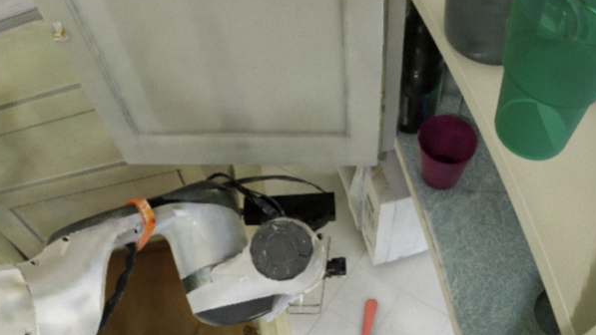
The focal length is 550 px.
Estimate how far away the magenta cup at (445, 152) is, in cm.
71.4
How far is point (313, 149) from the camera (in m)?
0.773
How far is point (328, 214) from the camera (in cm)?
75.6
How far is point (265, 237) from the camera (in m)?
0.592
